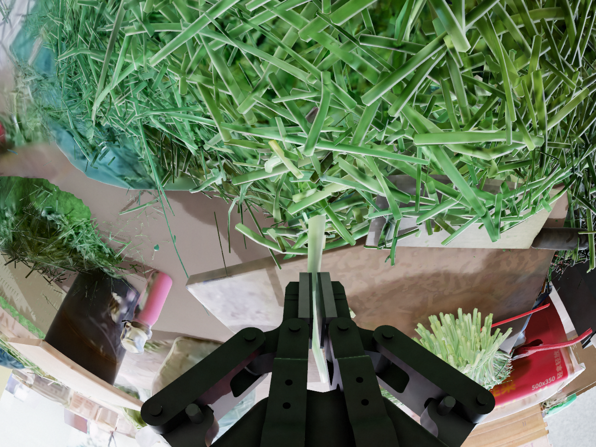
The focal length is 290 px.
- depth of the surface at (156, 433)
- I'd estimate 2.8 inches.
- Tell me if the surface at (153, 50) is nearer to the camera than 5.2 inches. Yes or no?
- no
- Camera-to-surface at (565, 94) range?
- Approximately 4.1 inches.
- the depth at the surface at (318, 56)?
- 6.1 inches or so.
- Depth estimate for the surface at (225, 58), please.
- Close to 7.6 inches.
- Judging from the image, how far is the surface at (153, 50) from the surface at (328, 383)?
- 23.0 inches
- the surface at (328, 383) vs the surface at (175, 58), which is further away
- The surface at (328, 383).
